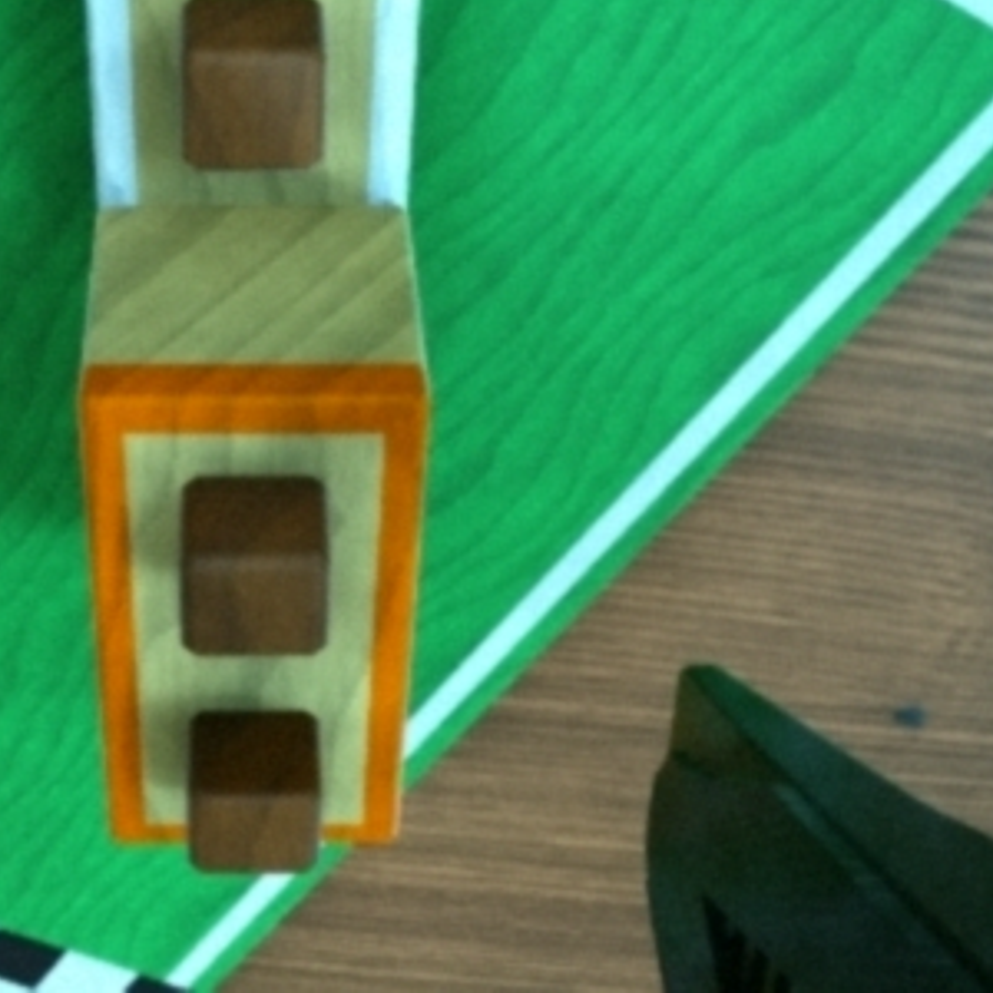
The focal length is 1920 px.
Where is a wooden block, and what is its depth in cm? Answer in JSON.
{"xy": [283, 474], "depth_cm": 17.5}
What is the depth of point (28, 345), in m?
0.226
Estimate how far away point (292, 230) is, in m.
0.190
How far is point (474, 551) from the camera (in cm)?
24.8
